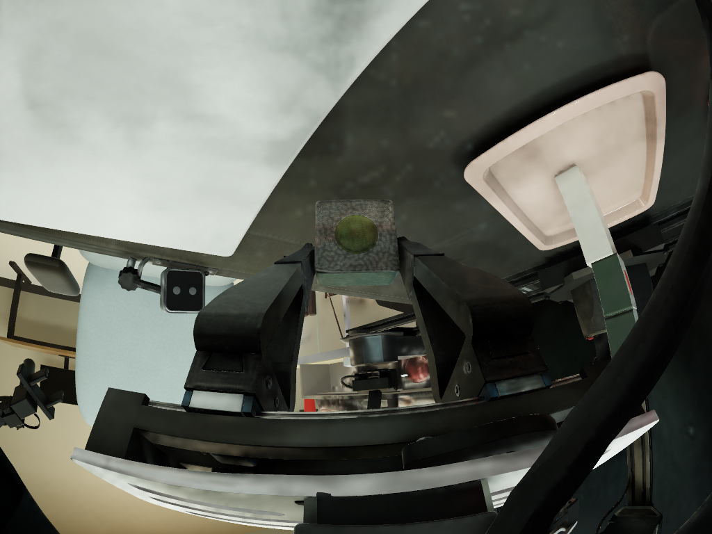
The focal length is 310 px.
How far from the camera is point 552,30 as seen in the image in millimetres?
92

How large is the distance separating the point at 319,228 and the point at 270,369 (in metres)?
0.07

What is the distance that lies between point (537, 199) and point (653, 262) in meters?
0.29

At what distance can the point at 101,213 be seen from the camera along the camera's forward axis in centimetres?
18.1

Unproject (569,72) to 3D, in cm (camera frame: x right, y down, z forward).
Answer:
(11.2, -10.2, 11.3)

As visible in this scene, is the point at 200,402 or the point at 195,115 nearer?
the point at 200,402

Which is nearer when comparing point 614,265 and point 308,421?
point 308,421

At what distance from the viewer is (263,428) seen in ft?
0.20

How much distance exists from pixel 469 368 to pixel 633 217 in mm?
378

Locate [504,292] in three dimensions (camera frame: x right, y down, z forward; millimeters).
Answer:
(43, 7, 82)

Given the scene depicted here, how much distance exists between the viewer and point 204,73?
105 mm

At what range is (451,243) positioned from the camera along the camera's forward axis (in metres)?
0.31

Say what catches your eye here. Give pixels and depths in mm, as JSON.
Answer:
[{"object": "pink tray", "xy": [621, 142], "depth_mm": 150}]

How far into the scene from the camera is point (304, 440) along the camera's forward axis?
0.06 meters

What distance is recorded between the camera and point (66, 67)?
2.90 inches

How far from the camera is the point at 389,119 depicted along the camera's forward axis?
151mm

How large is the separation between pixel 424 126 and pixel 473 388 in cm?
13.8

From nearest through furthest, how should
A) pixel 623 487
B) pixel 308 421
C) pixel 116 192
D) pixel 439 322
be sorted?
pixel 308 421, pixel 439 322, pixel 116 192, pixel 623 487
